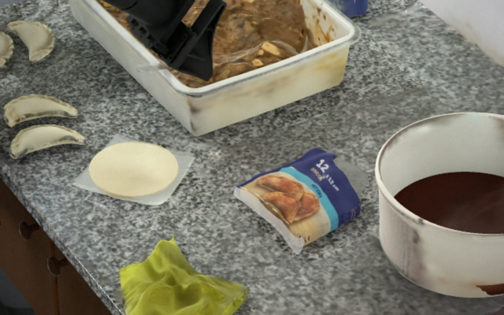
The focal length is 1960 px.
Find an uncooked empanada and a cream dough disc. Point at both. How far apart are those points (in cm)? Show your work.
Uncooked empanada: pixel (22, 109), depth ~ 268.9 cm
Cream dough disc: pixel (140, 165), depth ~ 260.9 cm
Difference in the image plane ~ 18.4 cm
Depth difference = 268.9 - 260.9 = 8.0 cm
Straight-line distance = sqrt(difference in the image plane**2 + depth difference**2) = sqrt(18.4**2 + 8.0**2) = 20.1 cm
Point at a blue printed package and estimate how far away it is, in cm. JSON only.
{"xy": [302, 188], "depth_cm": 254.4}
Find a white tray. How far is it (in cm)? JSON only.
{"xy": [227, 101], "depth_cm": 265.7}
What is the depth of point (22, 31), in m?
2.851
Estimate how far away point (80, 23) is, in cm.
288.7
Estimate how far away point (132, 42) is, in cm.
269.9
